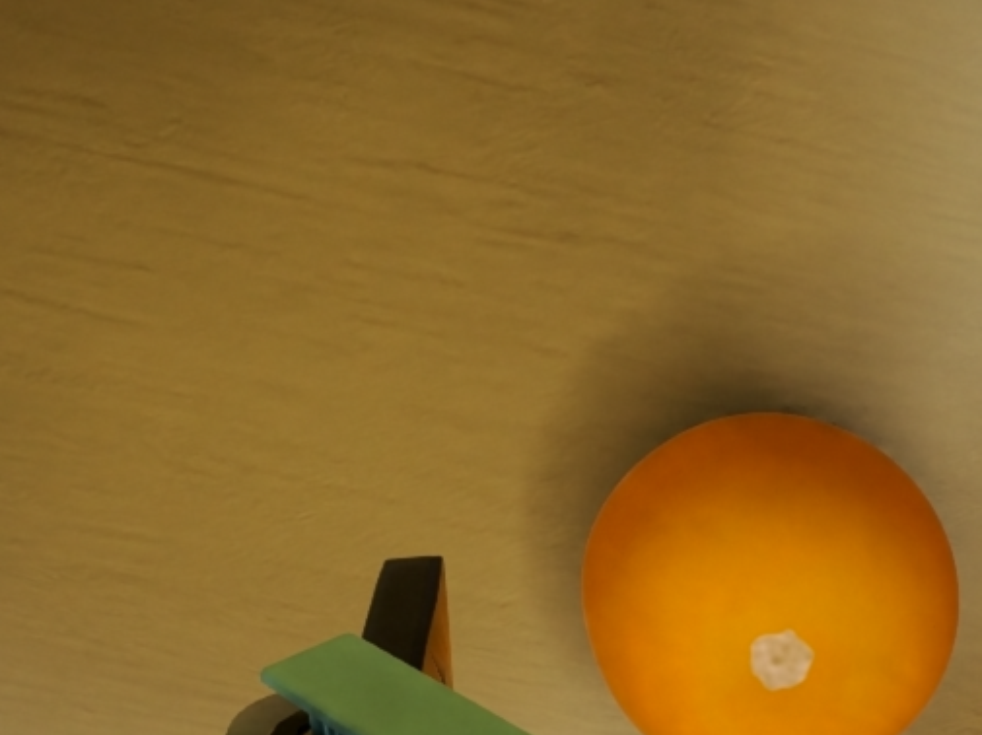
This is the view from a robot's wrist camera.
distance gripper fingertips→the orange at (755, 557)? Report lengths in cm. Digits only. 6.3
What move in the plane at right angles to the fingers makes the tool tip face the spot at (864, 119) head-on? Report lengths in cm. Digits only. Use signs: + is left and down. [-3.6, -4.7]
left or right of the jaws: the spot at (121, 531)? left
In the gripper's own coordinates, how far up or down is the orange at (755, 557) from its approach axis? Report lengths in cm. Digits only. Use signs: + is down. 2.4
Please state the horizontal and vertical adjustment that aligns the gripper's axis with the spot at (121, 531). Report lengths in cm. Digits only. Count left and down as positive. [12.4, 4.3]
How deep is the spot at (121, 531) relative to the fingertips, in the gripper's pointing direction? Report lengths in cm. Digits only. 11.5
